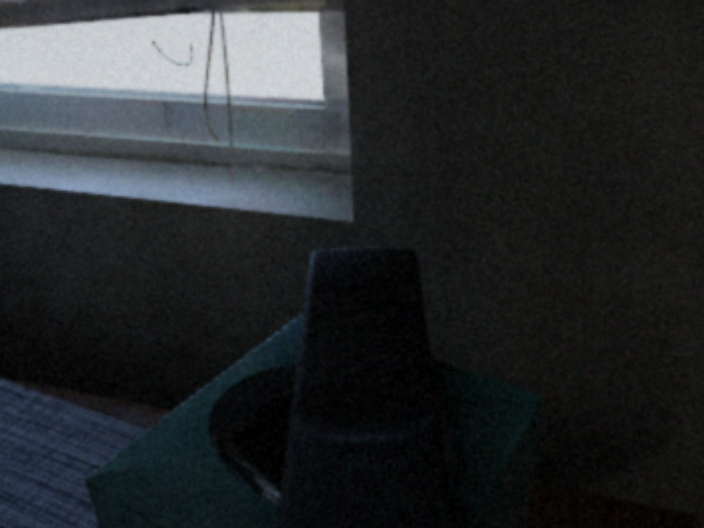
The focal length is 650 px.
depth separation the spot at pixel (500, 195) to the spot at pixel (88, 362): 19.1 cm
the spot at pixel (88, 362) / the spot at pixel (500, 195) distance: 38.5 cm
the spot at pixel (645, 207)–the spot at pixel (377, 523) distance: 26.4 cm
